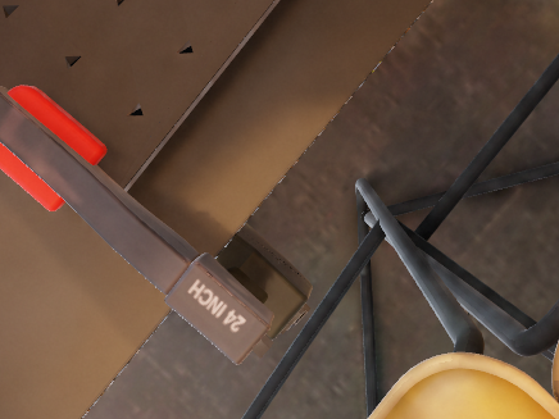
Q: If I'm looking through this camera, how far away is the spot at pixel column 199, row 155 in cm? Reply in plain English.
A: Relative to the camera, the spot at pixel column 199, row 155 sits at a depth of 38.1 cm.
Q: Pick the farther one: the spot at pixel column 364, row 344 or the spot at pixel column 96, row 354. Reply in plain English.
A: Looking at the spot at pixel column 364, row 344 and the spot at pixel column 96, row 354, the one further back is the spot at pixel column 364, row 344.
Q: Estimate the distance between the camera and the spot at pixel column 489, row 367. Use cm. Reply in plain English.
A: The camera sees the spot at pixel column 489, row 367 at a depth of 37.6 cm.
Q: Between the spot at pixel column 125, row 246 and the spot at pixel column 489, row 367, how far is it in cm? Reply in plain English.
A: Straight-line distance, the spot at pixel column 489, row 367 to the spot at pixel column 125, row 246: 12.6 cm.
